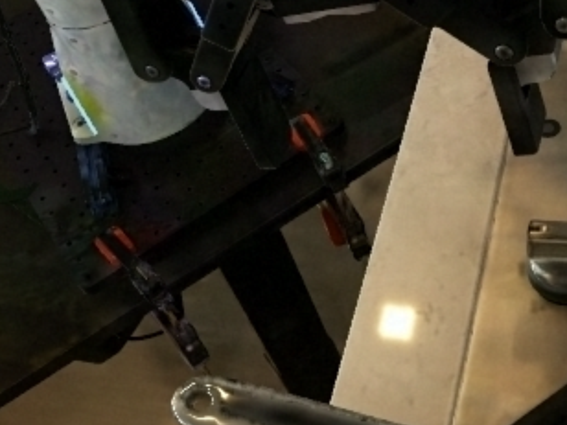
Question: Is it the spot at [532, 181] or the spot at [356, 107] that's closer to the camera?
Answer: the spot at [532, 181]

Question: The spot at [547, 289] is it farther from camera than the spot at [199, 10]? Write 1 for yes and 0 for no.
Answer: 0

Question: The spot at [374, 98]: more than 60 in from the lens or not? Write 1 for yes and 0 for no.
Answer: 0

